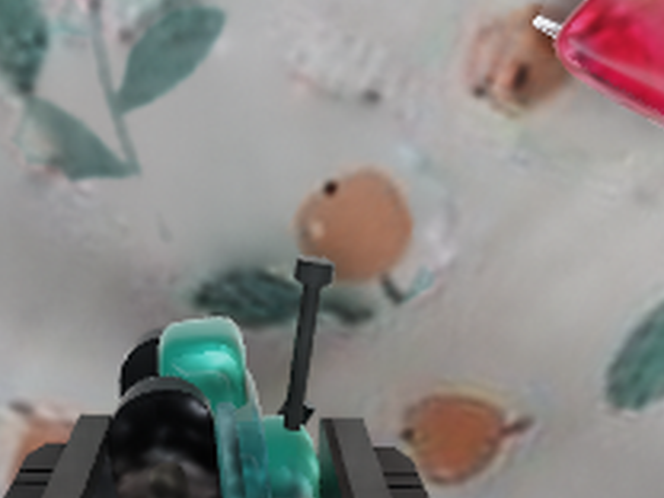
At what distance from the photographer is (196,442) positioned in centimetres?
13.1

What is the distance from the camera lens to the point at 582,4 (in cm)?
20.8

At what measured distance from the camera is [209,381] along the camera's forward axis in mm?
139

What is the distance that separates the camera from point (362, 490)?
0.128 metres

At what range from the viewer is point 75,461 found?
0.434ft

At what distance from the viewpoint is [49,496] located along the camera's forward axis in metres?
0.121

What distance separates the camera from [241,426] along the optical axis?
138 millimetres

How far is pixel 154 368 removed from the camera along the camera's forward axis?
15.5 centimetres

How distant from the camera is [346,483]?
0.427 feet

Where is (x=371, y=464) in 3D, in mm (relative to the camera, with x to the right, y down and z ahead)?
(6, 31, 137)
